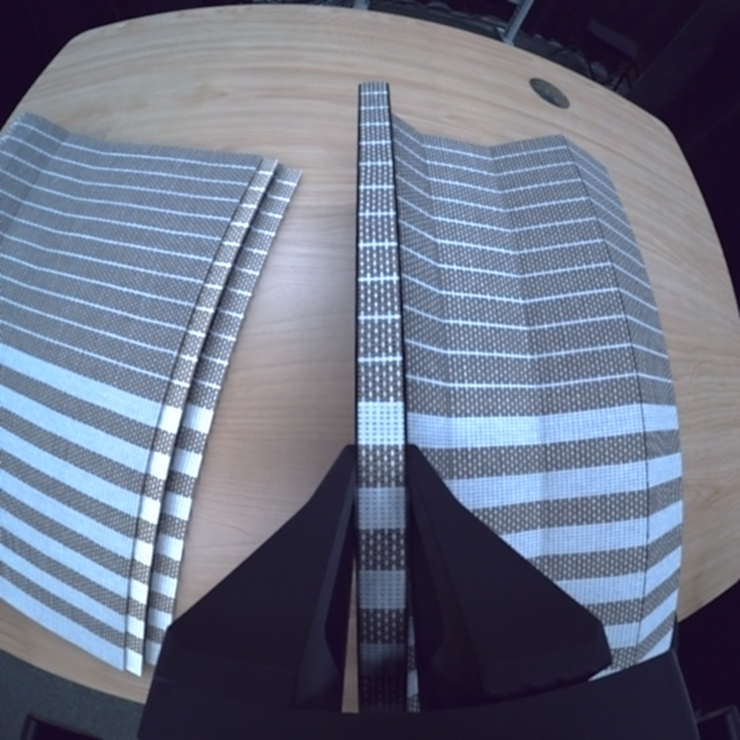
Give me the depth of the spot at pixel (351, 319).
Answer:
around 19.3 cm
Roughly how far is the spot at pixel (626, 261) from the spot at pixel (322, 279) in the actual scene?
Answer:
around 15.8 cm
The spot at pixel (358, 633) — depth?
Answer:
around 8.9 cm
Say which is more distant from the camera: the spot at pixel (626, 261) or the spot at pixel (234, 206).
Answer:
the spot at pixel (234, 206)
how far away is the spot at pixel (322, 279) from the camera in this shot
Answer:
around 19.5 cm
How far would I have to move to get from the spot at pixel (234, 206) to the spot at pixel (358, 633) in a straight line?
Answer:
around 20.0 cm
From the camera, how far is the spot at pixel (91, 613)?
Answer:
around 12.6 cm
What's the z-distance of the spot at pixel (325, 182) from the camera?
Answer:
around 20.8 cm
